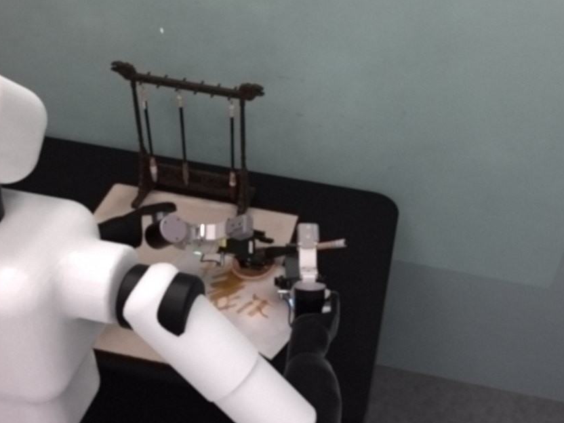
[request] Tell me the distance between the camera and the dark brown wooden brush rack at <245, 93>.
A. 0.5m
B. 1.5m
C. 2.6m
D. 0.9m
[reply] B
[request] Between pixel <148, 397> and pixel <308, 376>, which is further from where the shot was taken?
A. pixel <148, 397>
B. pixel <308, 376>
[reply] A
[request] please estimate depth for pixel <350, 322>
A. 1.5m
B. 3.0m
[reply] A
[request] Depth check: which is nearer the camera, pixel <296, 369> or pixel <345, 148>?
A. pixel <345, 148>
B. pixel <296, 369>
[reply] B
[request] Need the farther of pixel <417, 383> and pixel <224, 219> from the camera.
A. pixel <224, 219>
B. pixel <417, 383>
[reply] B
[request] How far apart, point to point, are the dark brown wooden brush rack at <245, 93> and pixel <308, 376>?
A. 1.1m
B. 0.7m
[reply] B
